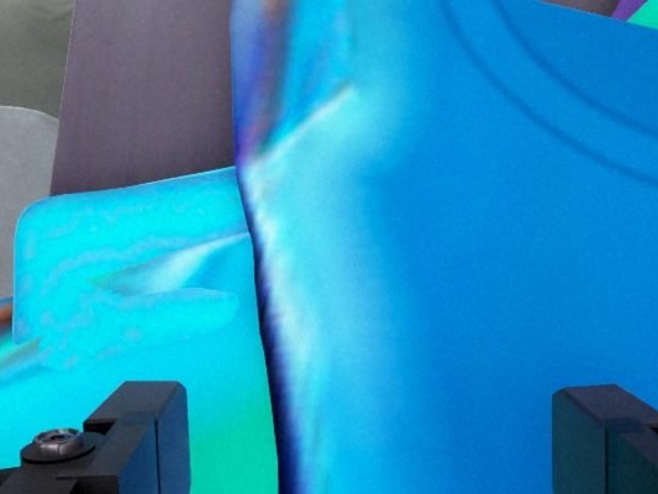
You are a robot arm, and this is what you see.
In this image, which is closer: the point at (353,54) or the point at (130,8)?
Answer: The point at (353,54).
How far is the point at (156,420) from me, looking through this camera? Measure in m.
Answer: Roughly 0.08 meters.
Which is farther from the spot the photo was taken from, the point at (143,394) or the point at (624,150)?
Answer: The point at (624,150).
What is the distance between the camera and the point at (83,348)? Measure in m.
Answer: Roughly 0.15 meters.
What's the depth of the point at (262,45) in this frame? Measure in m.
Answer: Roughly 0.19 meters.
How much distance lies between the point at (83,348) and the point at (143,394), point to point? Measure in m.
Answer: Roughly 0.07 meters.
